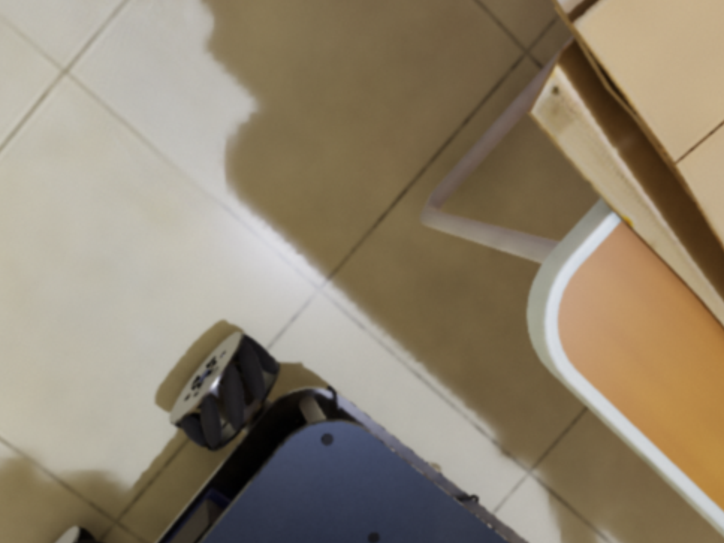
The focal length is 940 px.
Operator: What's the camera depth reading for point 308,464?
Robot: Point 308,464 sits about 0.96 meters away.
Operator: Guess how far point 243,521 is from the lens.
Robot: About 0.96 meters.
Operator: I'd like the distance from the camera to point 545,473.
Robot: Maybe 1.32 meters.
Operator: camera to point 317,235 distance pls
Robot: Estimated at 1.20 meters.
